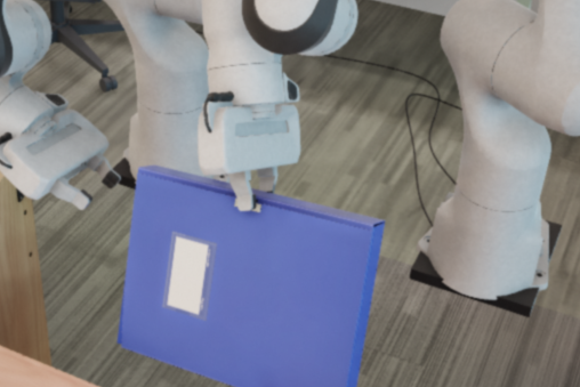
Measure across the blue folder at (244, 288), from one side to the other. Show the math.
Real size ≈ 24.2 cm
Opposite edges: (222, 383), (268, 193)
Size in pixels = √((268 - 222)² + (383 - 193)²) = 195 px
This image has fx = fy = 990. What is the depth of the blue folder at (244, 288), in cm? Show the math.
Depth = focal length · real size / size in pixels = 990 · 24.2 / 195 = 122.9 cm
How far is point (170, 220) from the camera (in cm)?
122.1
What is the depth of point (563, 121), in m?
1.138
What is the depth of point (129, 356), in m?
2.490
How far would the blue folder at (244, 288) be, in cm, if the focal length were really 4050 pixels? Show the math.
Depth = focal length · real size / size in pixels = 4050 · 24.2 / 195 = 502.6 cm
